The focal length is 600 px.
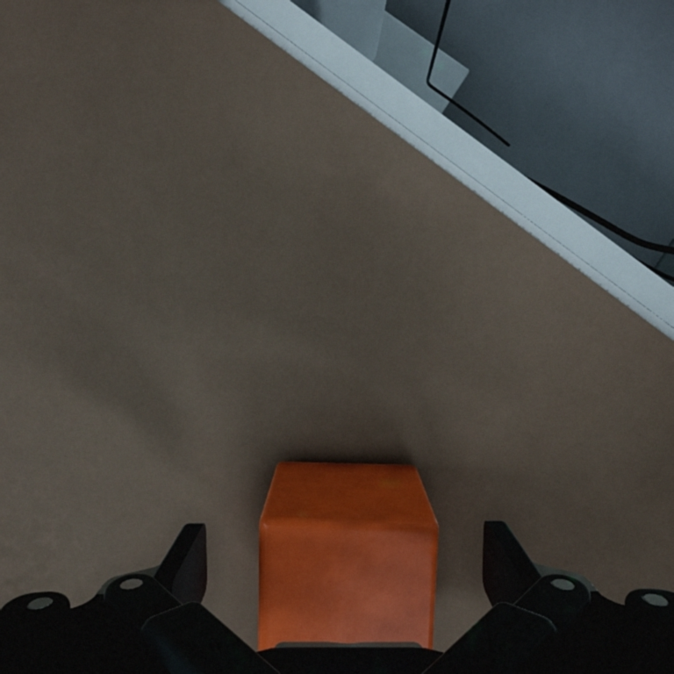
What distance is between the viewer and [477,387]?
21.0 centimetres

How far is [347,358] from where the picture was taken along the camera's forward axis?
0.685 feet

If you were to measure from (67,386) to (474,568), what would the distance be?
0.160 m

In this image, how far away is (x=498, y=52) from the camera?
2.996 feet

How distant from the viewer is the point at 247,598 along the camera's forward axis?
0.219m

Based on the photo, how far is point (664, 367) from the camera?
0.209m

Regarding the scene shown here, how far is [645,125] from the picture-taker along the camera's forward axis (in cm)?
92.5

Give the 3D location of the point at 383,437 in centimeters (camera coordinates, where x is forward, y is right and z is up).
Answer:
(21.2, 1.7, -3.6)

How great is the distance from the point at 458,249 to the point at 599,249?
4.9 centimetres

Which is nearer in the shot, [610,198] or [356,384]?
[356,384]

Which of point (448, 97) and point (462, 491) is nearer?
point (462, 491)

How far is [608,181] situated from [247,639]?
0.921 meters

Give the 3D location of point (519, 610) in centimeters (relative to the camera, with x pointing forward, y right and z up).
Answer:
(12.0, 3.7, -5.5)

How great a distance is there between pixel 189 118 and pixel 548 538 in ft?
0.634

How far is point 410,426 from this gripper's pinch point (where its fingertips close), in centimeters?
4.3

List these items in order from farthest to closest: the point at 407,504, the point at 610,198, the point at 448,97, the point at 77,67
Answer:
the point at 610,198, the point at 448,97, the point at 77,67, the point at 407,504

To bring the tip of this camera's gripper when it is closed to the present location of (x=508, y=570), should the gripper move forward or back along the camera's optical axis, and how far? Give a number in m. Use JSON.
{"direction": "back", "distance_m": 0.040}

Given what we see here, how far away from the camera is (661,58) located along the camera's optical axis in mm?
914

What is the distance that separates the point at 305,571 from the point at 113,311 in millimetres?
109

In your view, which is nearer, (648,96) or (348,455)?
(348,455)

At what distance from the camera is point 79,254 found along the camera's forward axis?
0.205 metres

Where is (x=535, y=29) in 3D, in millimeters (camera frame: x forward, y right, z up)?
(909, 303, 468)

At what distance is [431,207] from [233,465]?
11.4 centimetres

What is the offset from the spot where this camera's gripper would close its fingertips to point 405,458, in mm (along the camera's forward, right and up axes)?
(17, 22, 21)

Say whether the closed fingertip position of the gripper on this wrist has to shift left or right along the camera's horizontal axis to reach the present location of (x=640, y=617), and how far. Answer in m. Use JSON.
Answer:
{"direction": "right", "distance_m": 0.062}

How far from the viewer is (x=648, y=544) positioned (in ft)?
0.710

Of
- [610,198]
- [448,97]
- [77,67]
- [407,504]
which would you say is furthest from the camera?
[610,198]
